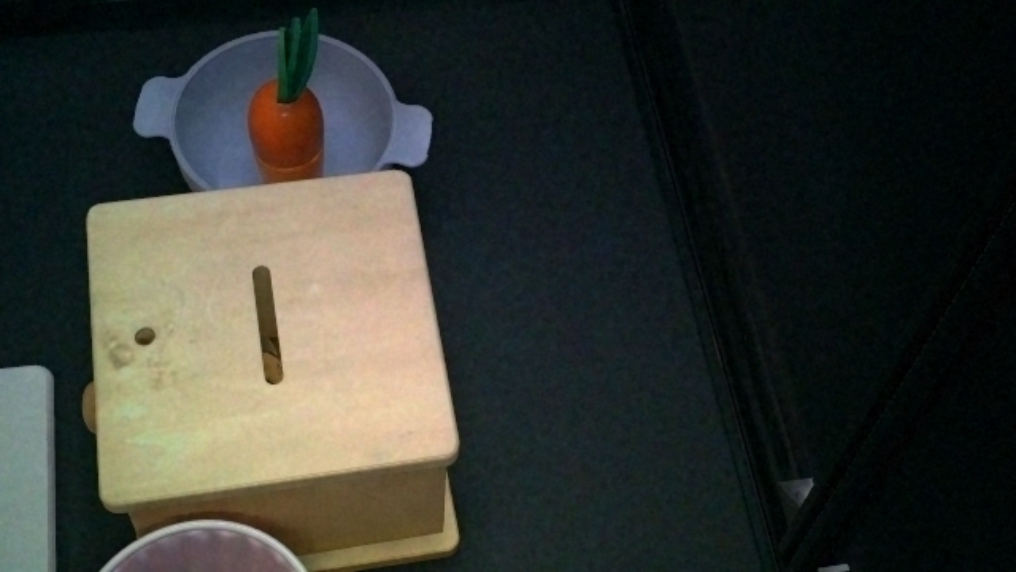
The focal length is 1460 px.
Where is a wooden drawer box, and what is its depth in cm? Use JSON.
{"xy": [343, 288], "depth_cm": 64.3}
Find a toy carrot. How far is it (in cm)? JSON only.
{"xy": [289, 99], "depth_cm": 72.2}
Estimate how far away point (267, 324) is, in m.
0.727
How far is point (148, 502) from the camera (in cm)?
58.9
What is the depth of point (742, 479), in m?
0.728
